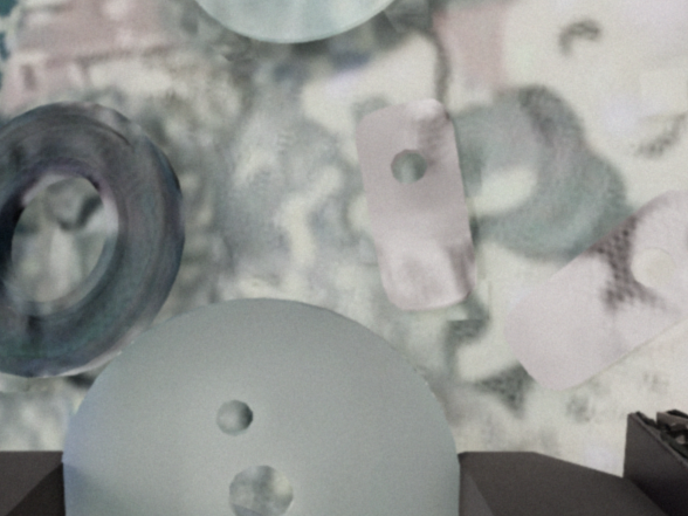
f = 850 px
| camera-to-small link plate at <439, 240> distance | 0.13m |
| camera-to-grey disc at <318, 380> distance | 0.09m |
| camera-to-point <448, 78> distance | 0.14m |
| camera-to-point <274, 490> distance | 0.14m |
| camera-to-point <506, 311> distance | 0.13m |
